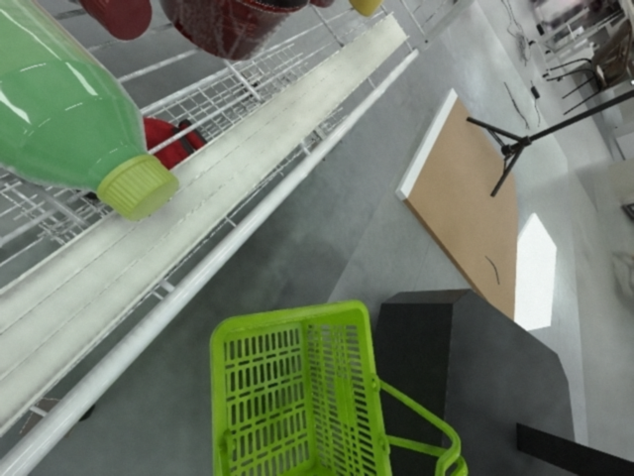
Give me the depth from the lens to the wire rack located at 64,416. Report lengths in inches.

4.3 inches

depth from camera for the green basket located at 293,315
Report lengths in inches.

13.5 inches

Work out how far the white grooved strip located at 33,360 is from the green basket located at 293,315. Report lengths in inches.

10.3 inches

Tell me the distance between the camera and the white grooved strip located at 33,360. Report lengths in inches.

4.1 inches

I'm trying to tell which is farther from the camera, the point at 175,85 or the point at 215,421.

the point at 175,85

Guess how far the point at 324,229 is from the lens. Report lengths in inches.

26.9 inches

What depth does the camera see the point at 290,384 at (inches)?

19.4 inches

